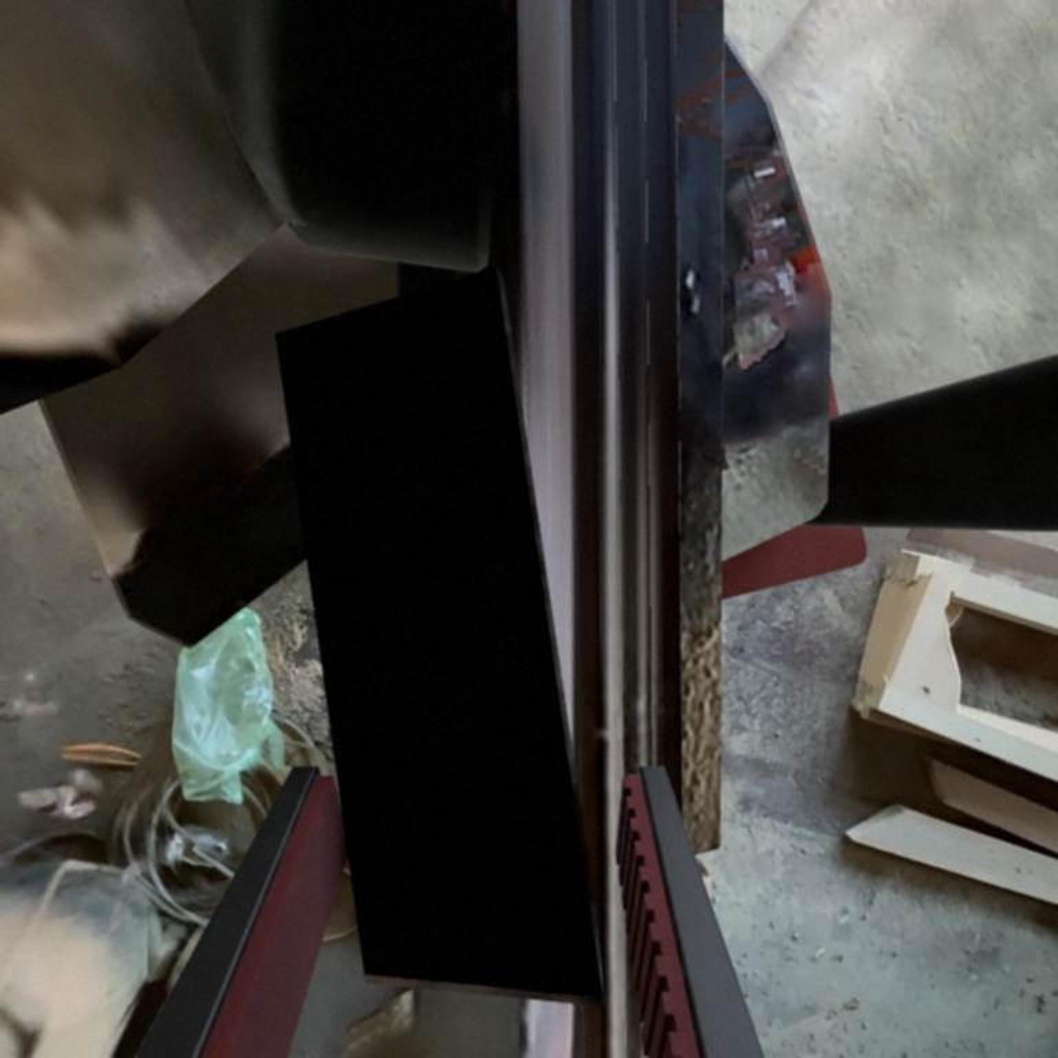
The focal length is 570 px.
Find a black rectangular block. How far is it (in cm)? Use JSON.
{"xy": [463, 919], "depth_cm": 9.9}
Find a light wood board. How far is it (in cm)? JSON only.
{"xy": [1003, 857], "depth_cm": 129.4}
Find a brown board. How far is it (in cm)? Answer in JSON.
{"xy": [1014, 820], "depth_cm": 125.6}
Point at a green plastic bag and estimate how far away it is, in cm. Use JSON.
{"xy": [221, 682], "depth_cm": 108.0}
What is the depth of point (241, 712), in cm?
110.4
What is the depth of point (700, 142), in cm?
17.2
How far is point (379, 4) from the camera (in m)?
0.043
